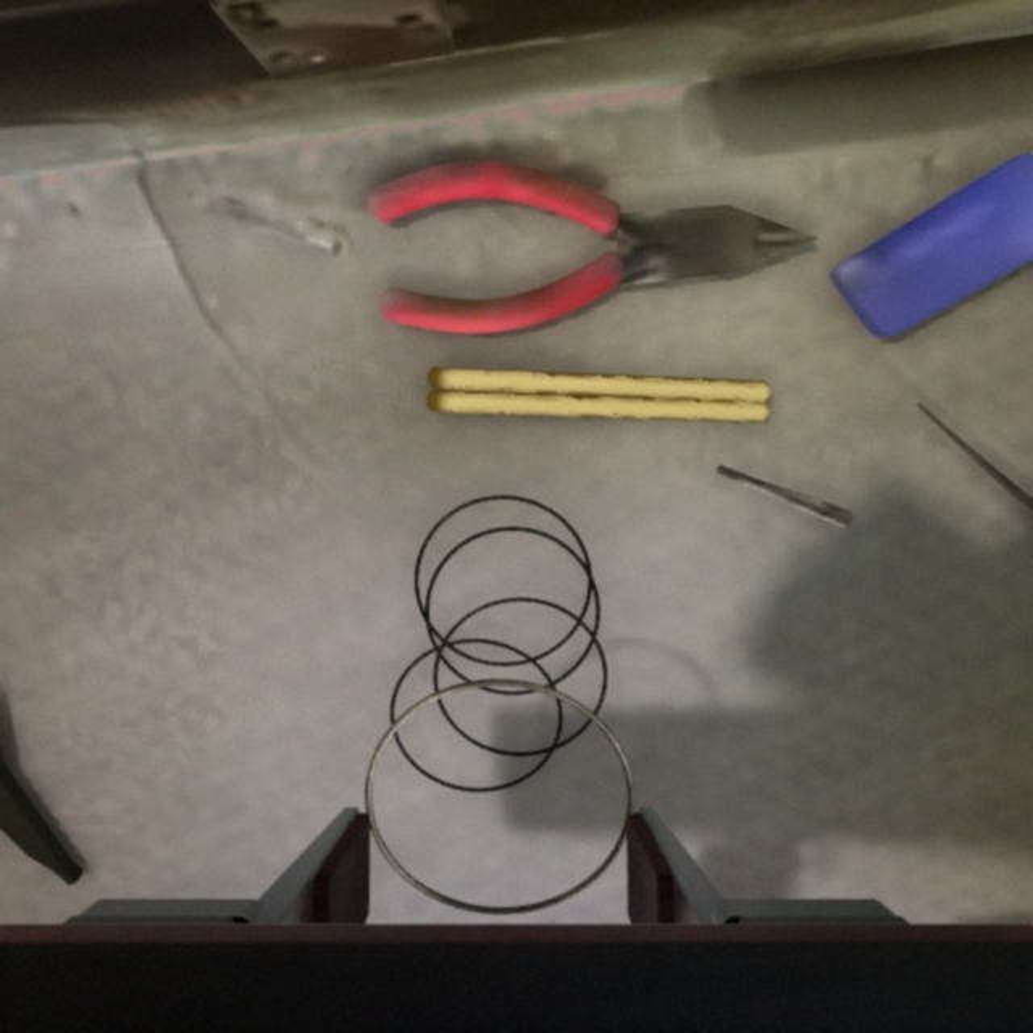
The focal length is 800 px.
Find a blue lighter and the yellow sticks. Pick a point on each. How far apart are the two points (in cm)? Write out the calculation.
Blue lighter: pixel (899, 288), depth ≈ 24.6 cm
Yellow sticks: pixel (704, 391), depth ≈ 25.6 cm
Difference in the image plane ≈ 6.5 cm
Depth difference = 25.6 - 24.6 = 1.0 cm
Straight-line distance = √(difference in the image plane² + depth difference²) = √(6.5² + 1.0²) = 6.6 cm
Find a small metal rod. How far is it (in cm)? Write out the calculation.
Position in the image: (830, 509)
Opposite edges: (716, 470), (851, 521)
Size in pixels = √((851 - 716)² + (521 - 470)²) = 144 px
Actual size ≈ 4.7 cm
Depth = focal length · actual size / size in pixels = 800 · 4.7 / 144 = 26.1 cm
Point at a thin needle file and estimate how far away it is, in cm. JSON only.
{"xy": [1001, 480], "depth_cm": 26.4}
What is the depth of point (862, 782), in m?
0.288
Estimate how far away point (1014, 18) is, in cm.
22.8
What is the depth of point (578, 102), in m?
0.248
